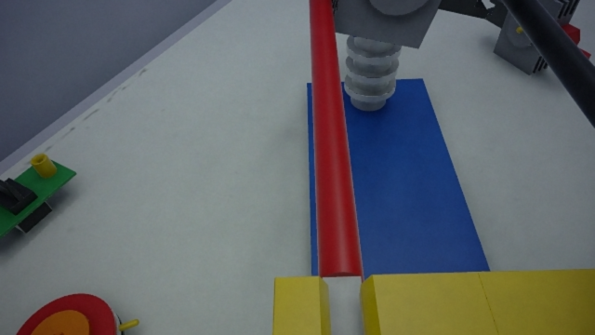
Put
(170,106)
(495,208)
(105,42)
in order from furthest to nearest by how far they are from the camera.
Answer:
(105,42) > (170,106) > (495,208)

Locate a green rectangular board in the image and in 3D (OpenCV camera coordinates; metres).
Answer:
(26, 194), at (-0.206, 0.021, 0.304)

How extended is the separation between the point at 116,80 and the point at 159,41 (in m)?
0.090

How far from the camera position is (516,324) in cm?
8.1

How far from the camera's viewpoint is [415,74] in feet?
1.428

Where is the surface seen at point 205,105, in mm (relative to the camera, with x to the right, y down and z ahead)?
(-96, -64, 417)

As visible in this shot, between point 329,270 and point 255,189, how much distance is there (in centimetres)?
24.0

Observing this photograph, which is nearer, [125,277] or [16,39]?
[125,277]

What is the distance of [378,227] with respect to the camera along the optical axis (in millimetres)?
295

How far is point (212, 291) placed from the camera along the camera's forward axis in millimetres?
279

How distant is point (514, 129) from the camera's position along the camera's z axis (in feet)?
1.218

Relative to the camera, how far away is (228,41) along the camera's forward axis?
501mm

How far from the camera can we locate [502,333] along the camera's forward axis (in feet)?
0.261

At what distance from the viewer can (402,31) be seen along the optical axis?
21.9cm

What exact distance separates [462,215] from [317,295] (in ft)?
0.797

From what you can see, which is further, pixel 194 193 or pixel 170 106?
pixel 170 106

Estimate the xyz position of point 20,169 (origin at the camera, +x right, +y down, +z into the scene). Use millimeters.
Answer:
(-254, 2, 368)

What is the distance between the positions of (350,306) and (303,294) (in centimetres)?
1.7
